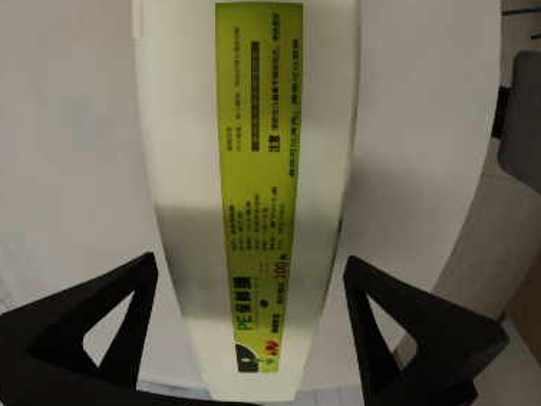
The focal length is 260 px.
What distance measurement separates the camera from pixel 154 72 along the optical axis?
7.5 cm

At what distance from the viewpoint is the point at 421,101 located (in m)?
0.167

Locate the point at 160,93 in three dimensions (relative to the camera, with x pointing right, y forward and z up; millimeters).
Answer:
(-37, 78, 37)

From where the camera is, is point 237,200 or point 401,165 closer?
point 237,200

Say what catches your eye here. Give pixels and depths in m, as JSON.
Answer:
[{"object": "cream box lid", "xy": [246, 159], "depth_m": 0.091}]

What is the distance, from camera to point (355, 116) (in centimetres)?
9.7

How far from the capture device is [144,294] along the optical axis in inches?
3.83

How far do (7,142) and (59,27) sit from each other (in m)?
0.125

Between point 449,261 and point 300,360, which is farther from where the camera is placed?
point 449,261

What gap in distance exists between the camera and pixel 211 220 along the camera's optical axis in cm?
10.1

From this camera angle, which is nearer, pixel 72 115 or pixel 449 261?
pixel 72 115

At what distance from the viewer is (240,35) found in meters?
0.071

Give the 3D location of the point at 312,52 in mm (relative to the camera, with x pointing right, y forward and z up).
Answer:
(14, 75, 49)

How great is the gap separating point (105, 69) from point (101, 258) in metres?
0.179

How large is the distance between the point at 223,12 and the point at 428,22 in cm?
17.0

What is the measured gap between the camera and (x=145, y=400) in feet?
0.103

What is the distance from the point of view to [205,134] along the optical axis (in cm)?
8.6

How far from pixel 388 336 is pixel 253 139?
13.37 inches
